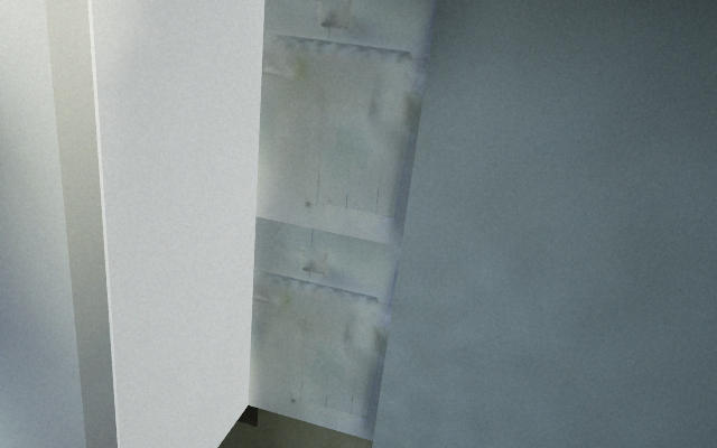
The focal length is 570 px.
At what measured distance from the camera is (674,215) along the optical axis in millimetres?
1579

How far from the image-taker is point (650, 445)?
1.831m

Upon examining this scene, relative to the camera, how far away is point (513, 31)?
153.5 centimetres

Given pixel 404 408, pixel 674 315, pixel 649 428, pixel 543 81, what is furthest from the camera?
pixel 404 408

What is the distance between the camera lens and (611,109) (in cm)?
153.3

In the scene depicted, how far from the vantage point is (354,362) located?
6.690 feet

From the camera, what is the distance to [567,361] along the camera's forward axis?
181.2cm

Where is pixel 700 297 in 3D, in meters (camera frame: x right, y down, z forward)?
(0.979, 0.210, 1.634)

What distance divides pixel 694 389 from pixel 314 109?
143.5 centimetres

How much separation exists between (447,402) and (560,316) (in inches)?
20.09

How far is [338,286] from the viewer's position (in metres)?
1.951

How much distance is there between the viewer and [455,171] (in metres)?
1.707

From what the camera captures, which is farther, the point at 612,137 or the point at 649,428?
the point at 649,428

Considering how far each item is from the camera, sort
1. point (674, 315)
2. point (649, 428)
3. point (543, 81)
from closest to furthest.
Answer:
point (543, 81)
point (674, 315)
point (649, 428)

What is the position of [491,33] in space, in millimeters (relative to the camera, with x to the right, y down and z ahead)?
(361, -519, 1551)

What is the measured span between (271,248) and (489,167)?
0.786m

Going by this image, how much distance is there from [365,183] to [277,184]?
0.304m

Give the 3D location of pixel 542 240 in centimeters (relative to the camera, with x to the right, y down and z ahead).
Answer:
(55.0, 4.8, 170.4)

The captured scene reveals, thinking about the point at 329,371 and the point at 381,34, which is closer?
the point at 381,34

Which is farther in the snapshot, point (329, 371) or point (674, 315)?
point (329, 371)

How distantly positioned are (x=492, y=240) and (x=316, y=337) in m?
0.730

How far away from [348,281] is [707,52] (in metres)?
1.211

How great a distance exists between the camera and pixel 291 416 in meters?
2.204
